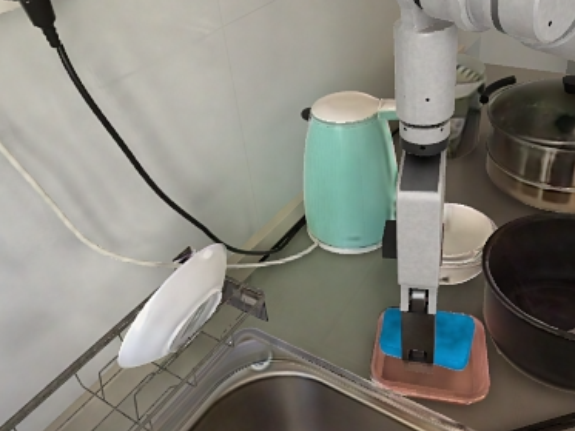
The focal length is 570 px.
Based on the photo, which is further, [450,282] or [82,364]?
[450,282]

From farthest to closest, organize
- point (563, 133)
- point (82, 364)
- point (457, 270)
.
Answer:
point (563, 133) > point (457, 270) > point (82, 364)

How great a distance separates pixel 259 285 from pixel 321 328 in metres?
0.14

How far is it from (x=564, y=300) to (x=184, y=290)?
53.9 centimetres

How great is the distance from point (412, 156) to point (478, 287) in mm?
397

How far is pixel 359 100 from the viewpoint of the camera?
34.16 inches

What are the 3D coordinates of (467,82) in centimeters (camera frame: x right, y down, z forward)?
(33.6, -24.8, 103.6)

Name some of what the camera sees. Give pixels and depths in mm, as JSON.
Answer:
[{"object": "large black container", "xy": [537, 265], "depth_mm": 833}, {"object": "teal electric kettle", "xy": [355, 171], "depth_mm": 856}, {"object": "white plate", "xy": [204, 271], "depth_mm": 656}]

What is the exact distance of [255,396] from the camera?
81.9 cm

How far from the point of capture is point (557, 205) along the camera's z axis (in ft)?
3.12

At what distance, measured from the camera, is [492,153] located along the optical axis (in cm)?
102.0

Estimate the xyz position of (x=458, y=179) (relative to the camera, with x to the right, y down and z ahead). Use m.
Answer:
(0.329, -0.070, 1.083)

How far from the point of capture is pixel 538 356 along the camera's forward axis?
2.197 ft

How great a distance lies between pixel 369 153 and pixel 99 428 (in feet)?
1.72

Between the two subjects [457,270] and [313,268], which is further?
[313,268]

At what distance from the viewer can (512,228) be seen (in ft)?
2.56

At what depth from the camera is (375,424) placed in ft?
2.46

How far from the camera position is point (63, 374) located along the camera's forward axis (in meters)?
0.69
